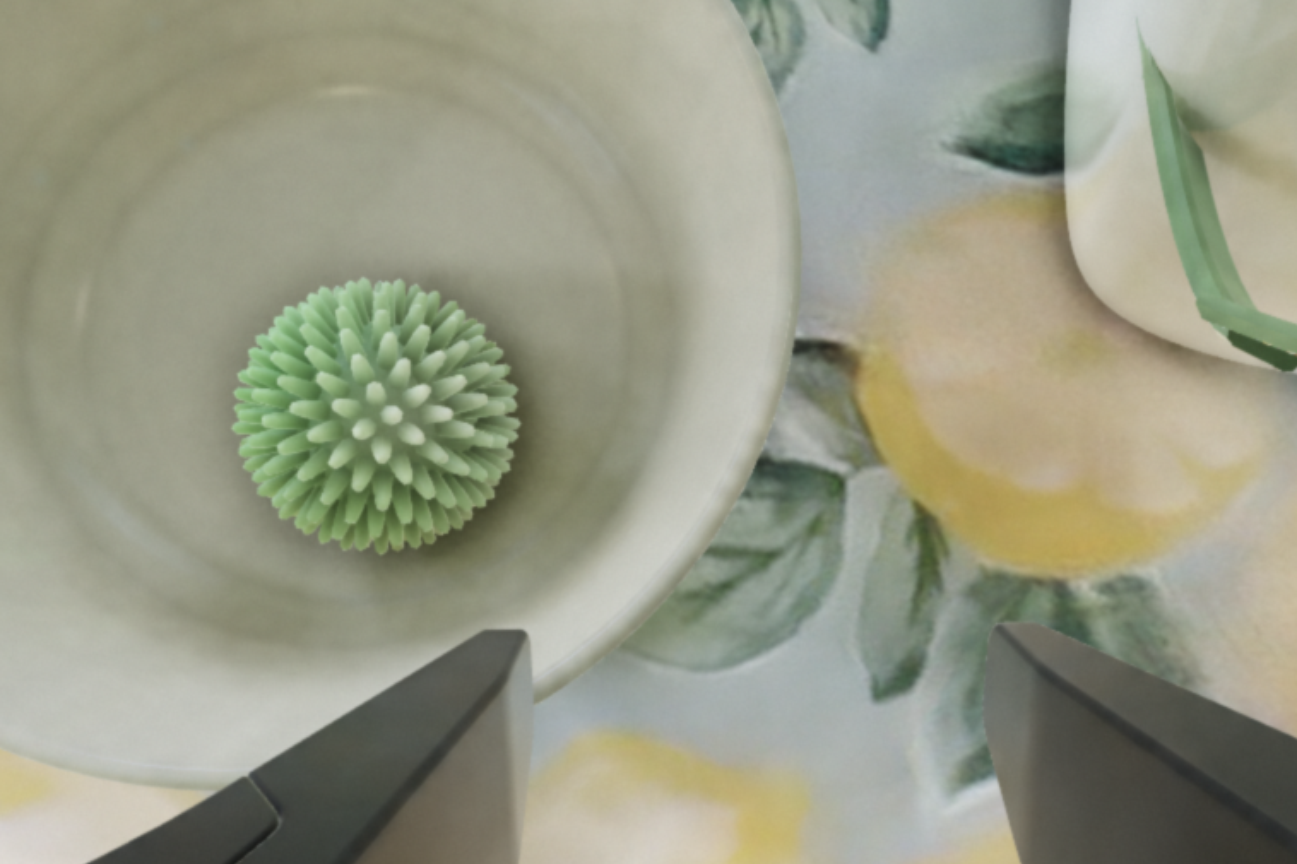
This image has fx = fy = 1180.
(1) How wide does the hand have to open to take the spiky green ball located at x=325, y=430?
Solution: 4.3 centimetres
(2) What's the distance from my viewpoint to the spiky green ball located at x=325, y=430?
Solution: 17.4 centimetres
